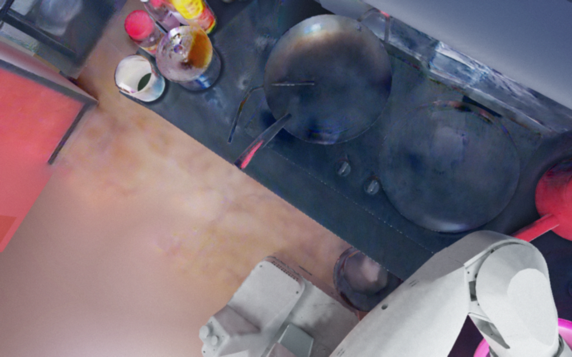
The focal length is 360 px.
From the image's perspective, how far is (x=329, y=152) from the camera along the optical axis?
104.8 cm

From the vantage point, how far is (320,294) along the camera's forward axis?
1.53 m

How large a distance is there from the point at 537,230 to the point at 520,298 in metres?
0.59

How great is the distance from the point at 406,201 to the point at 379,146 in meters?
0.17

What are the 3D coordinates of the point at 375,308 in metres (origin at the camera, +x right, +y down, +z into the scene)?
(0.124, 0.180, 0.497)

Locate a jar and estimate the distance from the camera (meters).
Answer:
(153,35), 1.047 meters

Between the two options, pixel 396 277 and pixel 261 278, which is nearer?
pixel 261 278

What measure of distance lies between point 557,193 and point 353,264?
90.5cm

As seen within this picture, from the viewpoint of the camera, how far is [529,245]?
18.74 inches

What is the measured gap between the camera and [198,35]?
1.03 m

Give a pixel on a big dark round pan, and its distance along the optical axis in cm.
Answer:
(457, 162), 92.7 cm

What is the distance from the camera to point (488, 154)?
92.6 cm

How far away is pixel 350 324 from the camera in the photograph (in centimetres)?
150.0

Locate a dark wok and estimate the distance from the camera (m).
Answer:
(347,44), 0.961 m

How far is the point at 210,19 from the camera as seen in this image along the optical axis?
1.10 meters

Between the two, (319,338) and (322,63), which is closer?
(322,63)

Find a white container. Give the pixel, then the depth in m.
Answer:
(129, 73), 1.129 m

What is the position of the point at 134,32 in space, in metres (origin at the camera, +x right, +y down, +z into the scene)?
(-0.428, -0.414, 1.016)

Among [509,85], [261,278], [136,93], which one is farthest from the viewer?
[261,278]

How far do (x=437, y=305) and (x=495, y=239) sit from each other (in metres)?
0.12

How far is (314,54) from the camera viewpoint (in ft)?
3.25

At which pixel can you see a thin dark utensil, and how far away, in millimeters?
(230, 135), 920 millimeters
